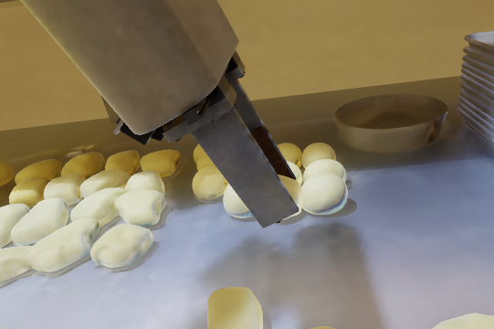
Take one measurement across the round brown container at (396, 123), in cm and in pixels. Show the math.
Real span ≈ 13.4 cm
Opposite edges: (336, 123), (442, 123)
Span in the image = 442 − 336 = 106 px
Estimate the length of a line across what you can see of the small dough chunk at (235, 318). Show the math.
Real span ≈ 3.6 cm
Opposite edges: (207, 318), (262, 318)
Span in the image = 262 − 207 = 55 px
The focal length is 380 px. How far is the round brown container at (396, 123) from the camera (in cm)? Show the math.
Depth = focal length × real span ÷ span in the image = 380 × 13.4 ÷ 106 = 48.0 cm
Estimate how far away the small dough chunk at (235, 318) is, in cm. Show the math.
Depth = focal length × real span ÷ span in the image = 380 × 3.6 ÷ 55 = 24.9 cm
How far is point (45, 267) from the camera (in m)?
0.337
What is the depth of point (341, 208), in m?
0.369
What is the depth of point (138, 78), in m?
0.145
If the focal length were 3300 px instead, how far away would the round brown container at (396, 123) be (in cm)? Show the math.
Depth = focal length × real span ÷ span in the image = 3300 × 13.4 ÷ 106 = 417.2 cm
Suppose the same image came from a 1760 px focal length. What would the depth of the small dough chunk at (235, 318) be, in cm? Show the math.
Depth = focal length × real span ÷ span in the image = 1760 × 3.6 ÷ 55 = 115.2 cm
